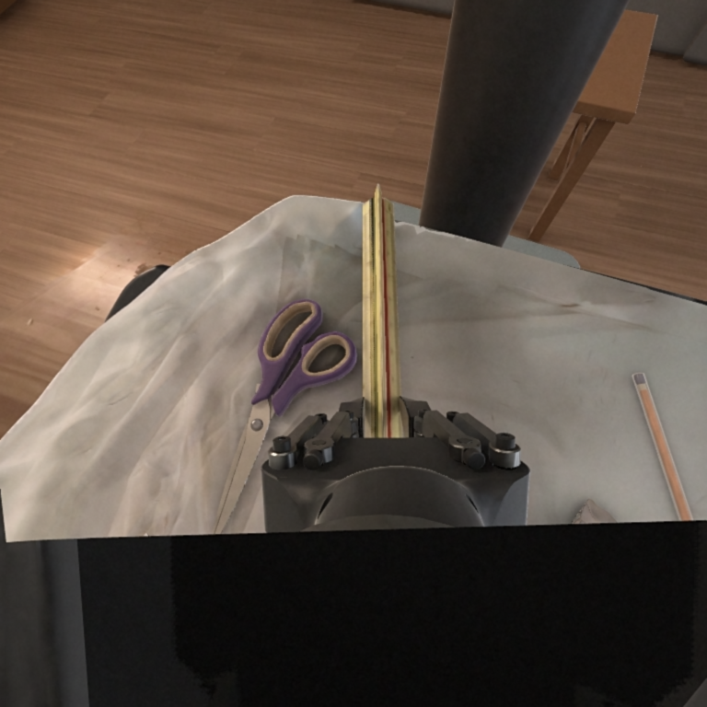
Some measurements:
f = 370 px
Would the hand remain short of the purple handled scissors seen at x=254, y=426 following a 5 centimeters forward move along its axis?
Nope
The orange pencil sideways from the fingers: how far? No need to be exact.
20 centimeters to the right
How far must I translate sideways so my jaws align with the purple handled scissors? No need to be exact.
9 centimeters to the left
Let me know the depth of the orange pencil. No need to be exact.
About 25 centimeters
